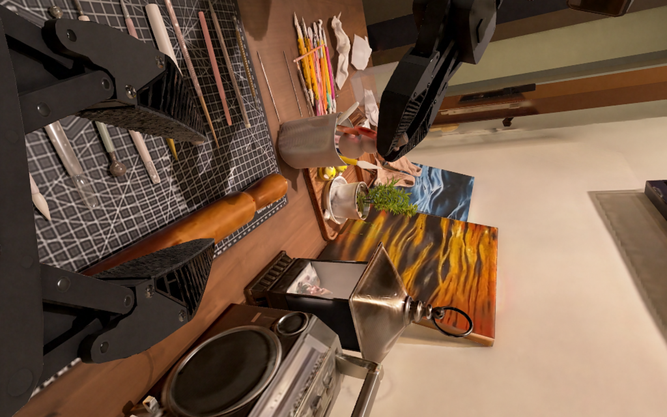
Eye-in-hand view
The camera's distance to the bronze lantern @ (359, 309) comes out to 38.6 centimetres.
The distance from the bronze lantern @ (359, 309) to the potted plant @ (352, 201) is 27.6 centimetres.
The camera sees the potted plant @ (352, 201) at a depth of 63.2 centimetres.
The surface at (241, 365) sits 34.0 centimetres from the camera.
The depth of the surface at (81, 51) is 9.9 centimetres.
